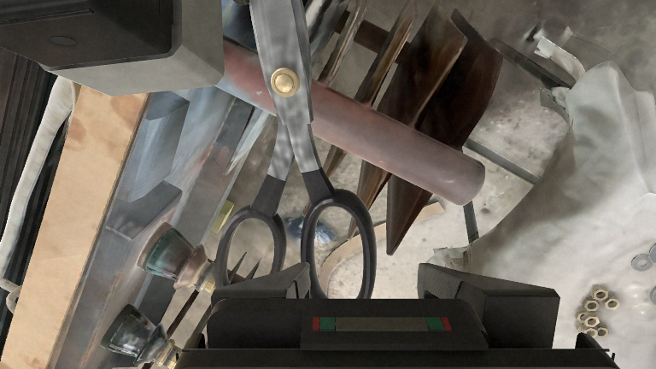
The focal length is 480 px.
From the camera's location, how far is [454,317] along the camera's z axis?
0.120 meters

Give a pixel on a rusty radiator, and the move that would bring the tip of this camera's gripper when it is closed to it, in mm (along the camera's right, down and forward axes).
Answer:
(445, 81), offset (147, -183, 458)

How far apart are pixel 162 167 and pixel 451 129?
0.963 ft

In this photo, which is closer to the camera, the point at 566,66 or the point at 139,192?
the point at 139,192

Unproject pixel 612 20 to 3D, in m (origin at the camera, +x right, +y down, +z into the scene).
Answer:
(0.672, -0.388, 1.136)

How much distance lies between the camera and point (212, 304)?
13.0 cm

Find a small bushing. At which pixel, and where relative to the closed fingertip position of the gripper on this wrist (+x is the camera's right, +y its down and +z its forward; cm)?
(184, 266), offset (-15.5, 4.0, 25.8)

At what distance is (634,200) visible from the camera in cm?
53.0

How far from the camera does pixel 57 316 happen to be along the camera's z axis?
411mm

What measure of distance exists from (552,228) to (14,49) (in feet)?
2.060

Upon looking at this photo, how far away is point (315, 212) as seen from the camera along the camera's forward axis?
9.46 inches

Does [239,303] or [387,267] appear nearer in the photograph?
[239,303]

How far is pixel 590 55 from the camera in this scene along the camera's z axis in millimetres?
1174

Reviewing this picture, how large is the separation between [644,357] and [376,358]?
693 mm

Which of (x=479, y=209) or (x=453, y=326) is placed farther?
(x=479, y=209)

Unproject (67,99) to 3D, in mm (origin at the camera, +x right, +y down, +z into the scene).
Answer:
(-244, -80, 451)

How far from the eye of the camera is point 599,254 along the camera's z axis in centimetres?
58.6

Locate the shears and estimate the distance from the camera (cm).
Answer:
[281, 41], 21.1 cm

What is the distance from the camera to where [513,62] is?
1017 millimetres

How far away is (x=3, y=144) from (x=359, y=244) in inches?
42.59
